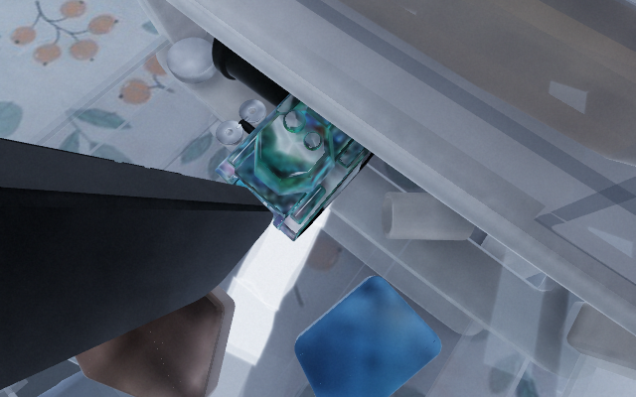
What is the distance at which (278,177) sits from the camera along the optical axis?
71 millimetres

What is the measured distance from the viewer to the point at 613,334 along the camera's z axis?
0.075m

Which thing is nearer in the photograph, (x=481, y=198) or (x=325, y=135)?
(x=481, y=198)

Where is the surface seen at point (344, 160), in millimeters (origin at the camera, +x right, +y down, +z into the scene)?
(8, -12, 81)

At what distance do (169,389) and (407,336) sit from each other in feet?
0.218

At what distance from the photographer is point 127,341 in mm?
71

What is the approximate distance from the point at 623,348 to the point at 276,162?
0.107m

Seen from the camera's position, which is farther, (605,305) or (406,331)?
(406,331)

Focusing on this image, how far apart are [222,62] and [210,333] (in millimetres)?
89

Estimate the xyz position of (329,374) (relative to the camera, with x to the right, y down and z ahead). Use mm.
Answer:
(3, 50, 74)

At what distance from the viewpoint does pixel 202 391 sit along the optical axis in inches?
2.70

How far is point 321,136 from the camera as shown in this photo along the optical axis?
0.074m

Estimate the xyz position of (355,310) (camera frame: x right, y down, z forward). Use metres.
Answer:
(0.011, 0.034, 0.079)

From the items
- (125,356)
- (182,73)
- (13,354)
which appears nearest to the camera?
(13,354)

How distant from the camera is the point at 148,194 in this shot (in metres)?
0.024

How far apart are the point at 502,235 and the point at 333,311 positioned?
2.12 inches

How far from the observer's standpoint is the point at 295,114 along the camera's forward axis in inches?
2.91

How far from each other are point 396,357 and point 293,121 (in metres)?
0.074

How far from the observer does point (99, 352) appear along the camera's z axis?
70 millimetres

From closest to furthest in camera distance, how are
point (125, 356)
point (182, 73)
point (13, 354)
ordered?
point (13, 354) < point (125, 356) < point (182, 73)

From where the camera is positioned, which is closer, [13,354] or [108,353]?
[13,354]

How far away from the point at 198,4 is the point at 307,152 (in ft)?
0.127

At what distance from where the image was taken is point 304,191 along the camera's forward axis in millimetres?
77
